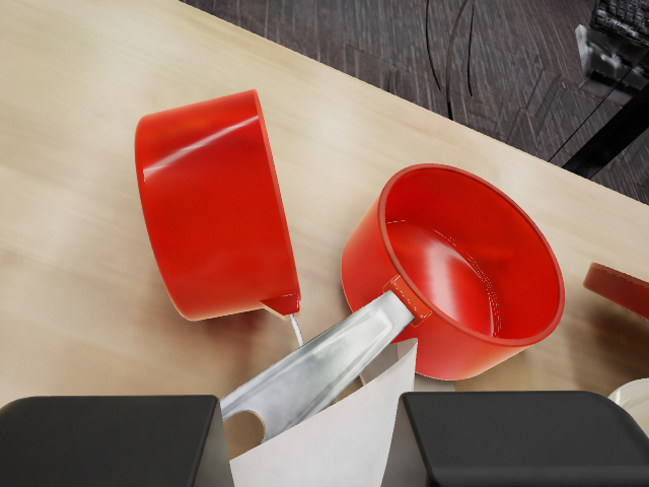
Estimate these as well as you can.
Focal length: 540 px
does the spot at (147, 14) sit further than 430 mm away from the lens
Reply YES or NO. NO
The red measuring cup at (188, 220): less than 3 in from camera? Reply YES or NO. NO
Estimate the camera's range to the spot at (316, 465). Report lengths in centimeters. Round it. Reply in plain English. In this image, the depth of the spot at (316, 465) is roughly 11 cm.
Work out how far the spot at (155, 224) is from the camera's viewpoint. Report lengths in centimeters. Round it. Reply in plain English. The spot at (155, 224) is at a depth of 13 cm.
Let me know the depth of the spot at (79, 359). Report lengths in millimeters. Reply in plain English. The spot at (79, 359) lies at roughly 156 mm from the camera.
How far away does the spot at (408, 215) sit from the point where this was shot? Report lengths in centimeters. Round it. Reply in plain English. In this image, the depth of the spot at (408, 215) is roughly 22 cm.
